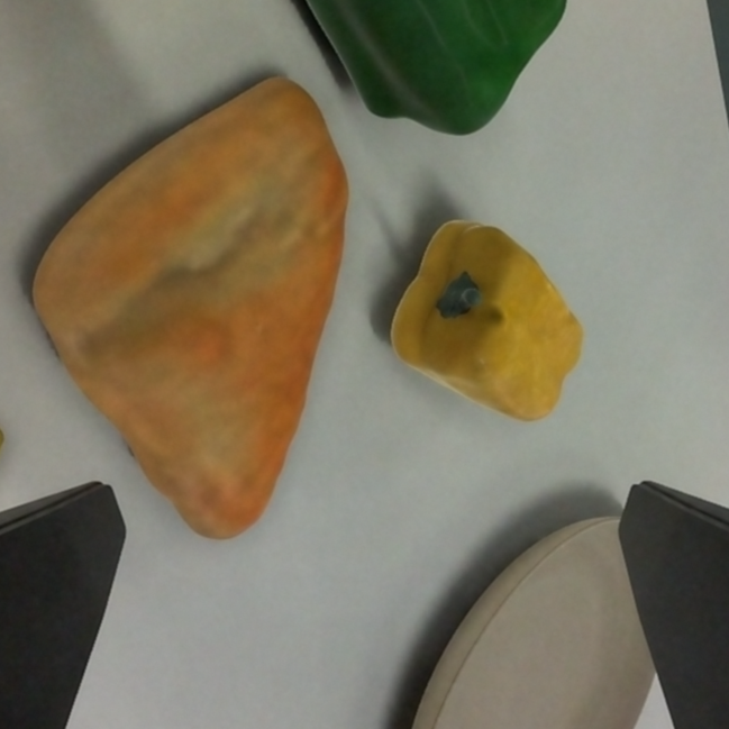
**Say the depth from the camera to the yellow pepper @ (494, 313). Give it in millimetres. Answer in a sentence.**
In this image, the depth of the yellow pepper @ (494, 313) is roughly 288mm.

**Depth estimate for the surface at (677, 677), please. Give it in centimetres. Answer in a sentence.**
From where the picture was taken, the surface at (677, 677) is about 9.9cm away.

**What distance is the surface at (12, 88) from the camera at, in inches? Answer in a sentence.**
Looking through the camera, the surface at (12, 88) is about 8.5in away.

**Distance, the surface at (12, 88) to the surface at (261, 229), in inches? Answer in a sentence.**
A straight line from the surface at (12, 88) to the surface at (261, 229) would be 2.9in long.

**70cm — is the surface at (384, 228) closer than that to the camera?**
yes

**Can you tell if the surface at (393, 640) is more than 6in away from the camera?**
yes

